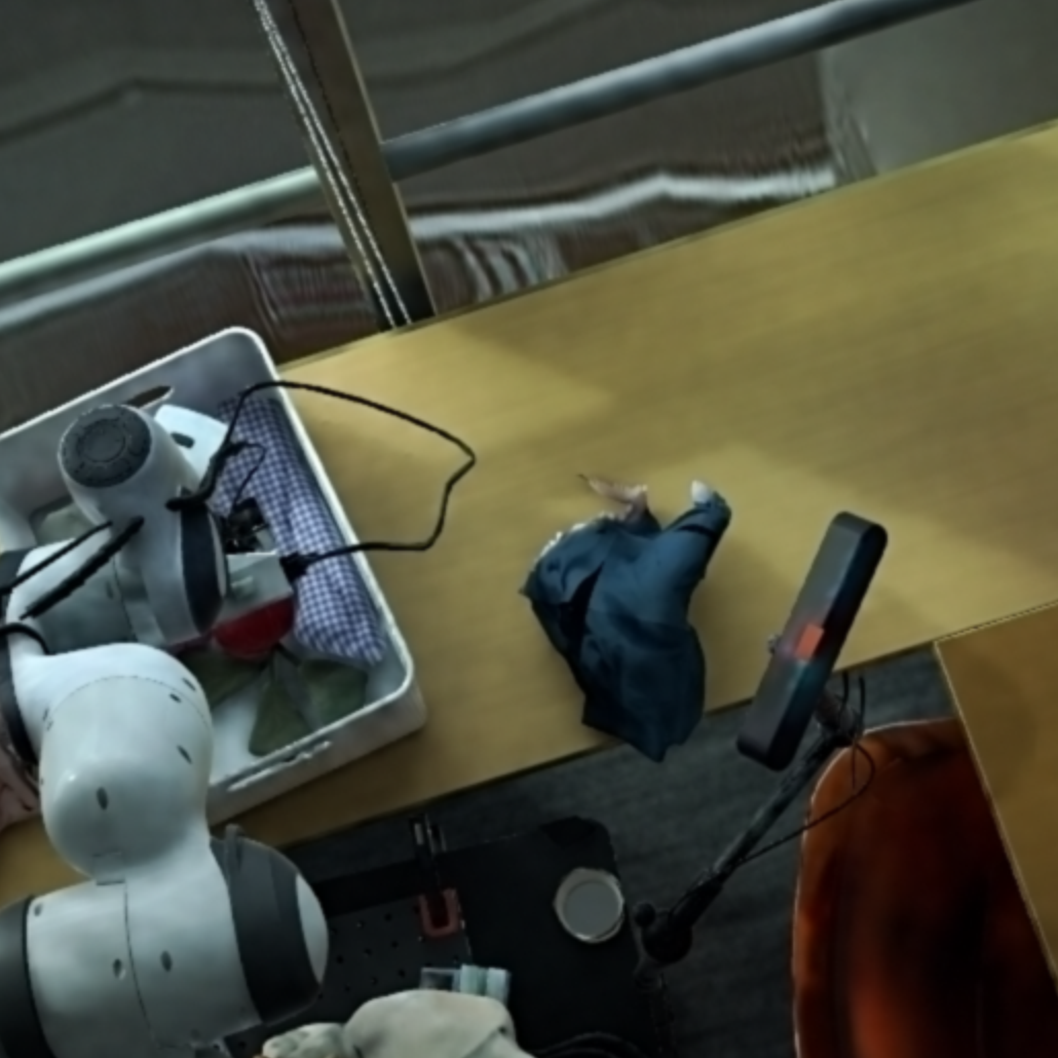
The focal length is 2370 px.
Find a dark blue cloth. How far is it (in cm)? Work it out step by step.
Position in the image: (650, 695)
Endpoints: (599, 731), (633, 489)
Apparent size = sqrt((633 - 599)^2 + (731 - 489)^2) = 244 px
Actual size: about 22.3 cm
Distance = focal length * actual size / apparent size = 2370 * 22.3 / 244 = 216.6 cm
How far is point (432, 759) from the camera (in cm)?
218.0
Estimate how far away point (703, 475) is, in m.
2.235
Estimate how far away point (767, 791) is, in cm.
289.6
